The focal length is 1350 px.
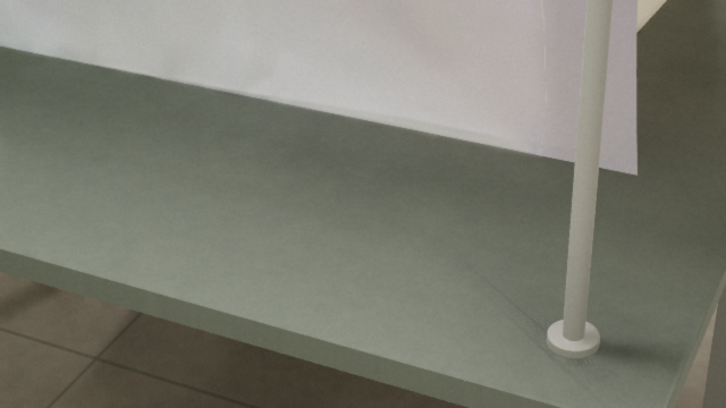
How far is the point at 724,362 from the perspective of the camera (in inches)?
70.14

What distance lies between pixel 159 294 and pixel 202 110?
0.290 meters

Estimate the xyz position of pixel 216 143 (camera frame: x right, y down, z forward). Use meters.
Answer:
(-0.134, -0.055, 1.231)

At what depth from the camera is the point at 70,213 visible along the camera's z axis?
3.732 ft

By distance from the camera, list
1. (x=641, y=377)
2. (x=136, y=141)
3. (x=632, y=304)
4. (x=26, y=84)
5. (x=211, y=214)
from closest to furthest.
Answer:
(x=641, y=377), (x=632, y=304), (x=211, y=214), (x=136, y=141), (x=26, y=84)

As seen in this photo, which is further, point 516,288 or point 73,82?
point 73,82

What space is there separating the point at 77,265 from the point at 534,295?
36.1 cm

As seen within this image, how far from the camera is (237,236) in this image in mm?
1103

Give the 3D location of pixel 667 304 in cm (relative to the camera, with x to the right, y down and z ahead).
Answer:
(22.9, 7.5, 101.4)

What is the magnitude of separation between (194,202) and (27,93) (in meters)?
0.274

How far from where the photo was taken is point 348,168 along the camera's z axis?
3.901 feet

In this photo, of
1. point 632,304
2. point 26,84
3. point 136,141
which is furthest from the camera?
point 26,84

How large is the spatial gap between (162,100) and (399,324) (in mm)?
419

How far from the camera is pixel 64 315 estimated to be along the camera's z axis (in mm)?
2236

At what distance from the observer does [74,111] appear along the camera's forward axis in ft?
4.223

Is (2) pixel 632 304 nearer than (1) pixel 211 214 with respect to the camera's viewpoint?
Yes

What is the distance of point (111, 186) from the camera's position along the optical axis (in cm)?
117.2

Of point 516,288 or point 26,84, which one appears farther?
point 26,84

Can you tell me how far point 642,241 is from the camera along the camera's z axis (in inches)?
42.66

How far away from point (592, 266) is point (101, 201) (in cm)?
41.7

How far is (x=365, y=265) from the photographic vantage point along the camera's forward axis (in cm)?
106.5

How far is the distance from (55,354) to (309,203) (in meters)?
1.129

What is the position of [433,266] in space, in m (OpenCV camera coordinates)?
(0.056, 0.049, 1.061)
